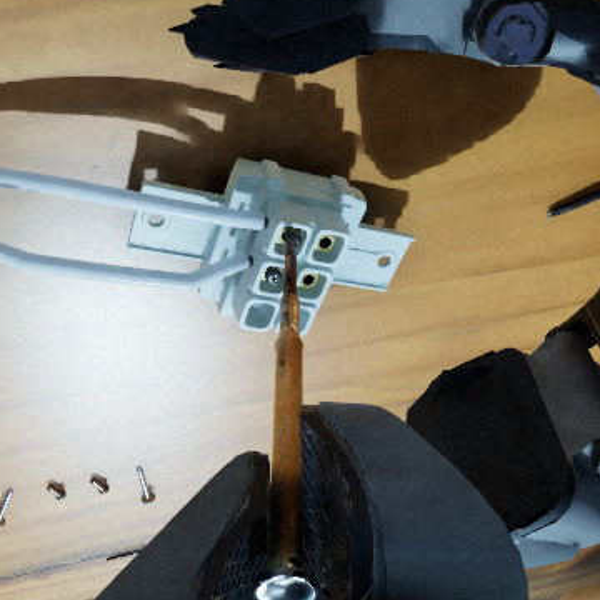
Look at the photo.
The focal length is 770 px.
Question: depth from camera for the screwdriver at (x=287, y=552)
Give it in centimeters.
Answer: Roughly 10.8 cm from the viewpoint.

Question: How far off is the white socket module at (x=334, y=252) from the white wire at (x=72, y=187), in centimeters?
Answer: Estimated: 6.5 cm.

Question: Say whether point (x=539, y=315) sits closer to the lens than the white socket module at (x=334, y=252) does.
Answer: no

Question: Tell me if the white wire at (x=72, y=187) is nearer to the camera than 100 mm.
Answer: no

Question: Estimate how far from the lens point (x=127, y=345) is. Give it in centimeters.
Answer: It's roughly 23.8 cm from the lens.

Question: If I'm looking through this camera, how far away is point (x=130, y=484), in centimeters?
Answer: 27.9 cm or so.

